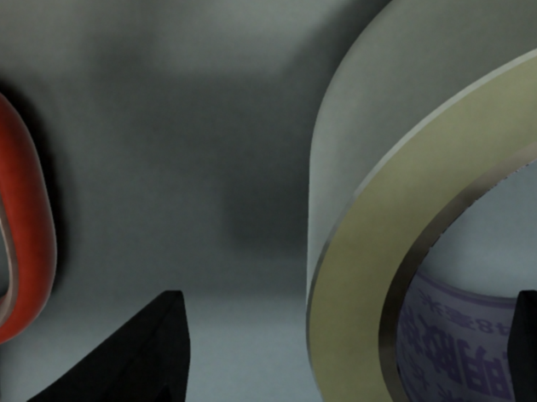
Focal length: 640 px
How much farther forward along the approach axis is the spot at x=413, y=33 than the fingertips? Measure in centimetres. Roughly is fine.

2 cm

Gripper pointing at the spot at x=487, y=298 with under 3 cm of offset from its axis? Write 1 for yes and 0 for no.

0

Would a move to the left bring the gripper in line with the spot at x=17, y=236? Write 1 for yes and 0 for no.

1

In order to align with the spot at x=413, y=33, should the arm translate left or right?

right

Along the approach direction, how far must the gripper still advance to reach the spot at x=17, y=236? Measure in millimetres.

33 mm

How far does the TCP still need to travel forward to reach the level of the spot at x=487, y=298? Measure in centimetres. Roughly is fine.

4 cm

